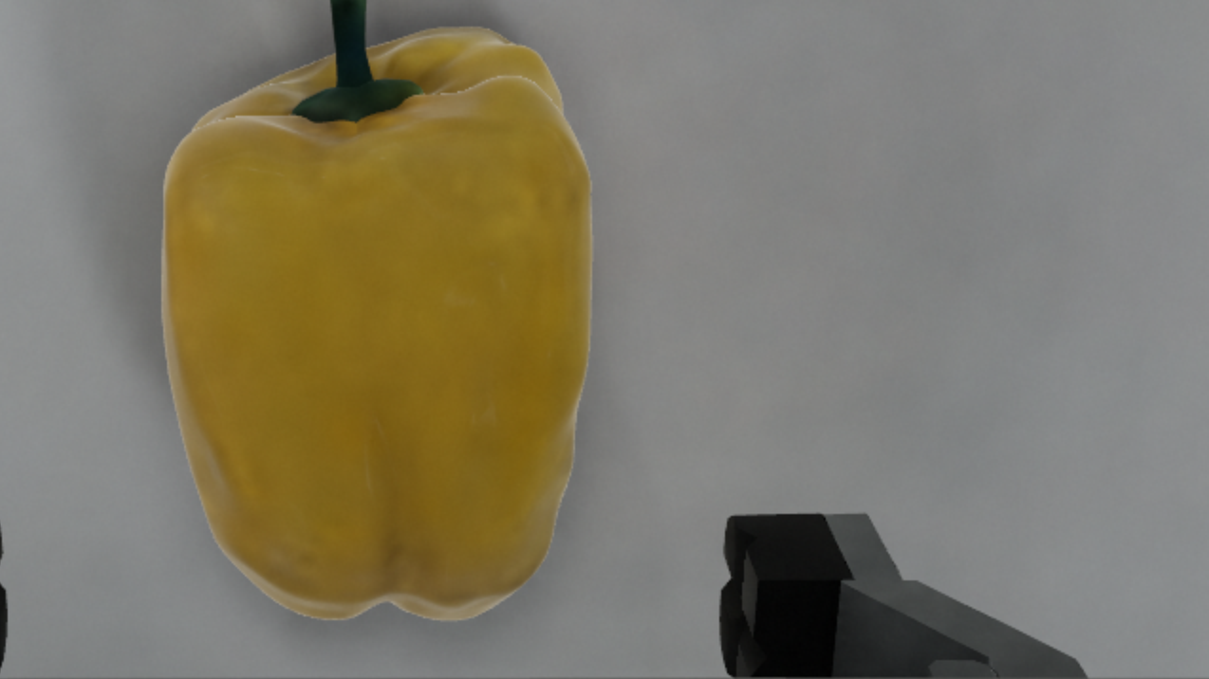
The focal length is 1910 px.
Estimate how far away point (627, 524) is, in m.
0.35
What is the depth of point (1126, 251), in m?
0.34
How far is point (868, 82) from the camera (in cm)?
33.3
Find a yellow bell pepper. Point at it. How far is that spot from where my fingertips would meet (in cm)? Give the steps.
Where the fingertips would meet: at (363, 566), depth ≈ 20.9 cm
Yellow bell pepper: at (414, 253), depth ≈ 27.1 cm
Forward = object depth - fingertip depth = 27.1 - 20.9 = 6.2 cm
Right of the fingertips ≈ 0.7 cm
Down from the fingertips ≈ -3.5 cm
Distance = sqrt(forward^2 + right^2 + down^2) = sqrt(6.2^2 + 0.7^2 + (-3.5)^2) = 7.2 cm
